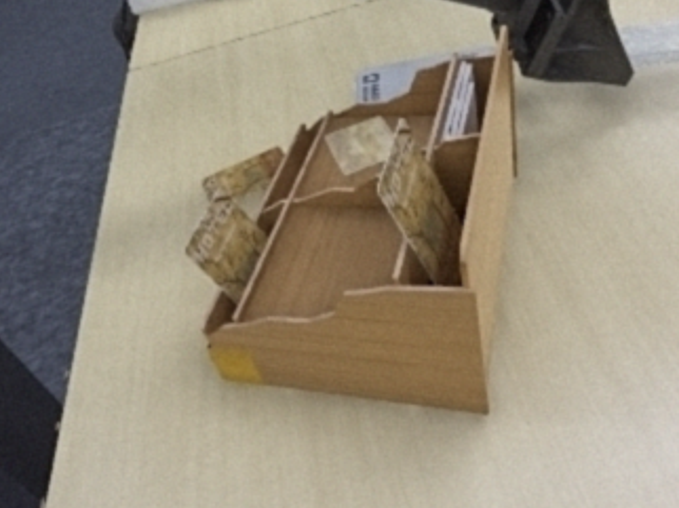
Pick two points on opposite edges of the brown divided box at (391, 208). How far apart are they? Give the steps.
Physical size ≈ 15.7 cm
Opposite edges: (266, 194), (508, 221)
Apparent size = √((508 - 266)² + (221 - 194)²) = 244 px
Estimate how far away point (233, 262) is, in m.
0.383
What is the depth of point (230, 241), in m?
0.386
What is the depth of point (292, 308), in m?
0.344
